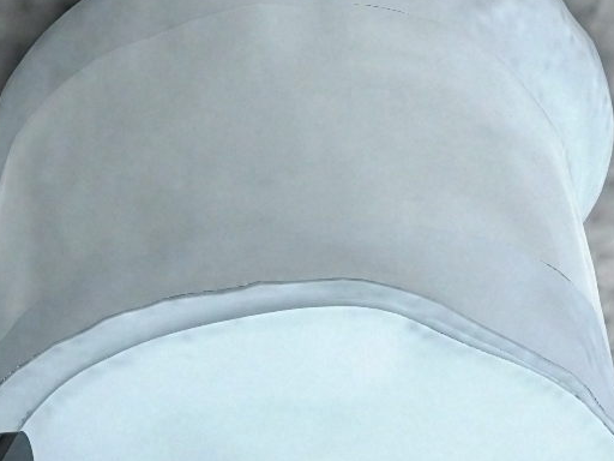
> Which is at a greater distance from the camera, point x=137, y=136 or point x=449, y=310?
point x=137, y=136
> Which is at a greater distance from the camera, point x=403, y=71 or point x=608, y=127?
point x=608, y=127
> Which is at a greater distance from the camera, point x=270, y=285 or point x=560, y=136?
point x=560, y=136
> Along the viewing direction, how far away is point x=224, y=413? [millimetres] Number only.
215
